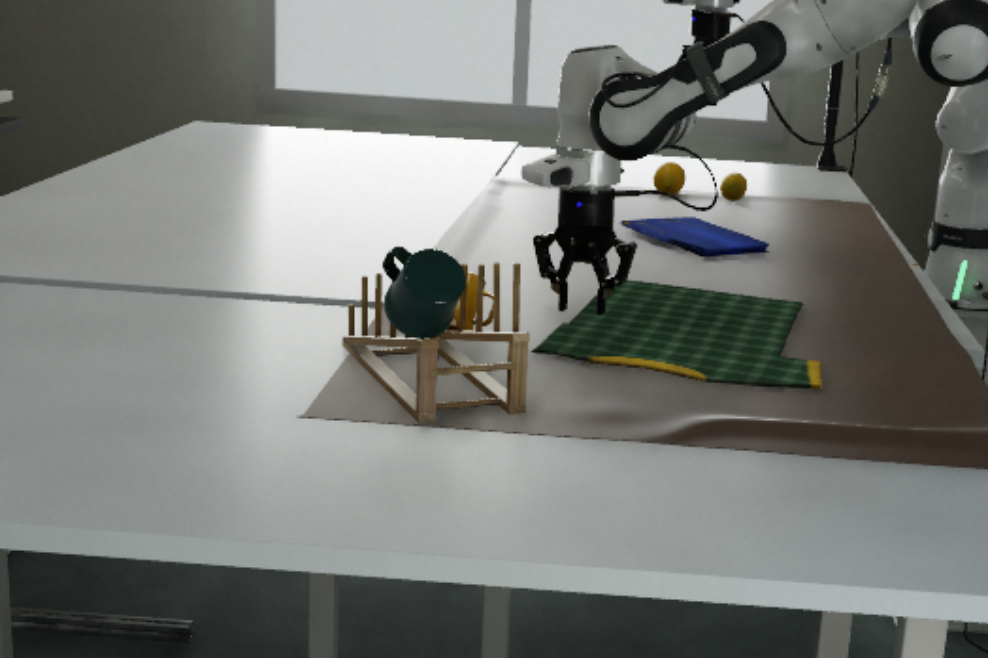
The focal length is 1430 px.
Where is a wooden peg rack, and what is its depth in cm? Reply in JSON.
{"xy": [425, 366], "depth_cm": 150.5}
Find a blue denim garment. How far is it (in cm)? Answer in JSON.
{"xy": [694, 240], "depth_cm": 244.5}
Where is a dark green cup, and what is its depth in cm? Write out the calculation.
Position in the image: (423, 279)
Edges: (424, 248), (424, 338)
Size in pixels = 338 - 248 = 90 px
Physical size: about 9.6 cm
Distance from the camera = focal length * physical size / size in pixels = 1430 * 9.6 / 90 = 152.5 cm
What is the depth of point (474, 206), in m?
2.667
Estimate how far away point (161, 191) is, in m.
2.629
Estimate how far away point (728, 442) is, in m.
1.523
